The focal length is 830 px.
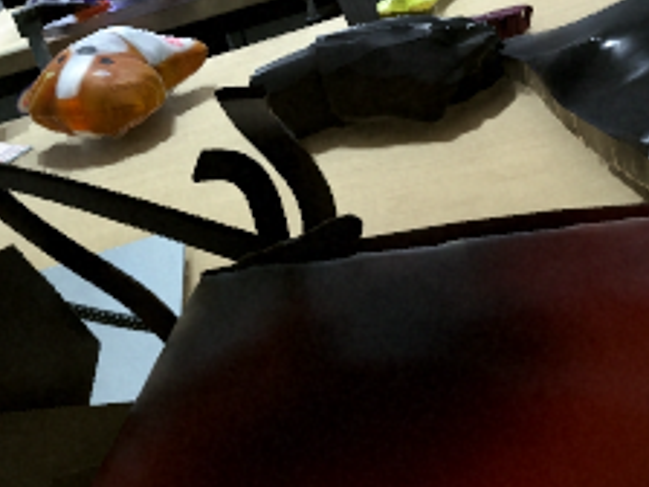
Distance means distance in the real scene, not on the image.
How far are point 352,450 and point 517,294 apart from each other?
3.6 cm

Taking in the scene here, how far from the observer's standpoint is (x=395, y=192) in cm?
40.5

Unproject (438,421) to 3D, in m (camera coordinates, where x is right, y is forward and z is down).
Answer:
(0.013, 0.095, 0.021)

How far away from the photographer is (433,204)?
384 millimetres

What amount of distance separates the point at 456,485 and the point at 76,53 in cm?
55.3

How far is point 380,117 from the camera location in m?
0.480

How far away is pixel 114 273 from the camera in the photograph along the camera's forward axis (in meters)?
0.241

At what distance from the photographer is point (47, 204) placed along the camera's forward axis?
20.57 inches

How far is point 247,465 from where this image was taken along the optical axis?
0.315ft

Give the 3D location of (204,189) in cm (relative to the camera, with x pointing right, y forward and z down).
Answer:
(-6.9, 47.3, -3.0)

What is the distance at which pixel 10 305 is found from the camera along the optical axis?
0.170 meters

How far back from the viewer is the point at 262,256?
6.33 inches

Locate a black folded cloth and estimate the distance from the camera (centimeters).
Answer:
(328, 94), 47.0 centimeters
